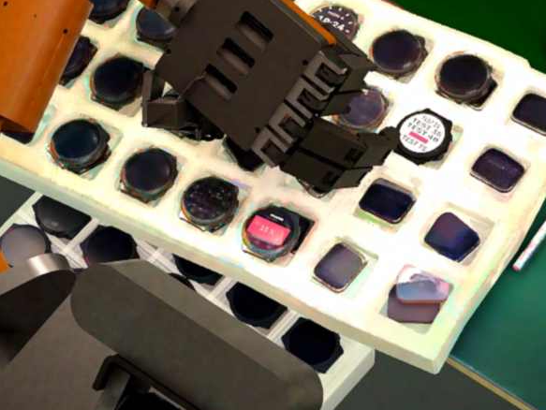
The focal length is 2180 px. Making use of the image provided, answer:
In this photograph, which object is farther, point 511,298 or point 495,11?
point 495,11

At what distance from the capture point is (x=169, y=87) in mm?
2143

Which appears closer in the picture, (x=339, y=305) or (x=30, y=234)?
(x=339, y=305)

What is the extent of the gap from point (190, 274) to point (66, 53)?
0.283m

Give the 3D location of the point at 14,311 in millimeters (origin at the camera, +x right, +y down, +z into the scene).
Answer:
(-184, 76, 1548)

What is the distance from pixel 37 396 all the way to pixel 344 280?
24.25 inches

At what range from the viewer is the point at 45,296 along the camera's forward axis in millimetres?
1553

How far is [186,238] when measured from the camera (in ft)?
6.753

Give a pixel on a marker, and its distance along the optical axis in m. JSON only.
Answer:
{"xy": [543, 230], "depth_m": 2.042}

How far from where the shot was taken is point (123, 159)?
2111 mm

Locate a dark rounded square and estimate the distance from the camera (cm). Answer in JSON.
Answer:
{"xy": [333, 277], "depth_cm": 201.9}

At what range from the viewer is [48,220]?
2208 mm

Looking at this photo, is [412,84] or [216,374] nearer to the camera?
[216,374]

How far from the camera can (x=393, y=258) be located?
2014 mm

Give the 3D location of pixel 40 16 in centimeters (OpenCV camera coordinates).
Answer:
(-21.3, -17.3, 199.3)

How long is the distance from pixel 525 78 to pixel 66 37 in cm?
44.4

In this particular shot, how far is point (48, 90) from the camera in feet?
6.608

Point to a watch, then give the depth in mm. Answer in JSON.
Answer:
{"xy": [280, 226], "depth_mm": 2040}

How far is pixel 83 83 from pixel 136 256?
181mm

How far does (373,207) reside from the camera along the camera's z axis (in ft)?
6.723
